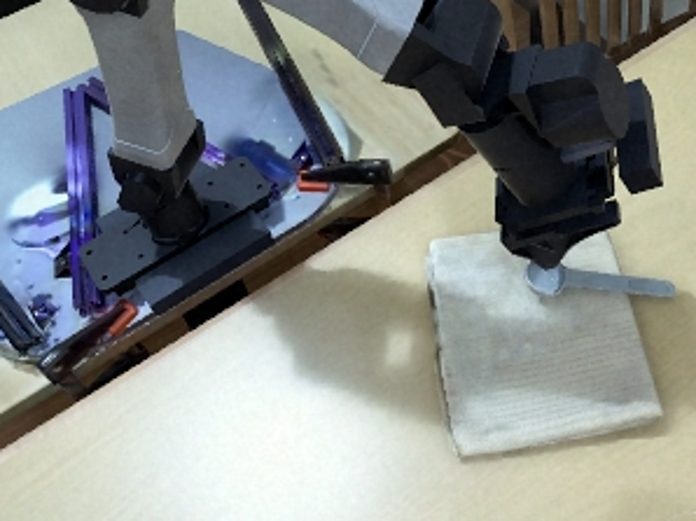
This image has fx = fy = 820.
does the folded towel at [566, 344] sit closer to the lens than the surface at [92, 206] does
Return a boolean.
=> True
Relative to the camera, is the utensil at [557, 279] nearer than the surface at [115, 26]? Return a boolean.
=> False
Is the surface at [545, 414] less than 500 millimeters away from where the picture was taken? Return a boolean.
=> False
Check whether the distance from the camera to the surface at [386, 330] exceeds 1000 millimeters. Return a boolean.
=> False
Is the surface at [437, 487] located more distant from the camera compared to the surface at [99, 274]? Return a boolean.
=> False
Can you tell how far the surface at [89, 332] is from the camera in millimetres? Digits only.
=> 866
